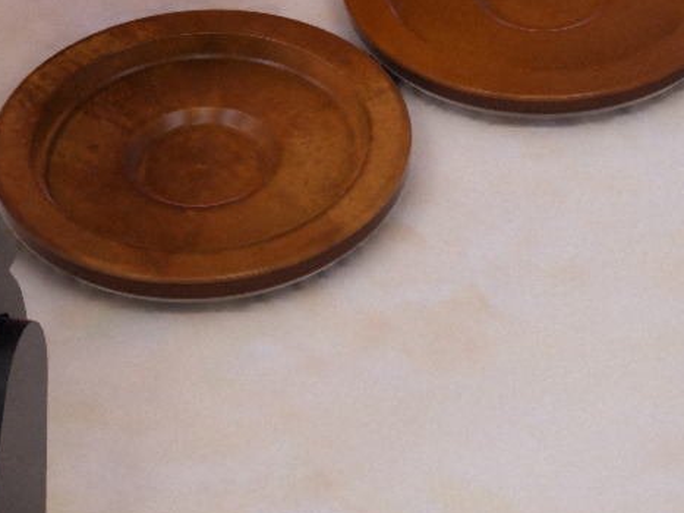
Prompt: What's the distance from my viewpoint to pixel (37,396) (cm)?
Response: About 102.4 cm

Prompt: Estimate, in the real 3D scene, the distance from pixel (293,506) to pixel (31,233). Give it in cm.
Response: About 11.5 cm

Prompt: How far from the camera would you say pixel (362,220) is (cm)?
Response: About 120.9 cm

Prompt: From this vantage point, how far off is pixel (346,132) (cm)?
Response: About 124.6 cm

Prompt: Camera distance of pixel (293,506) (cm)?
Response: About 114.9 cm

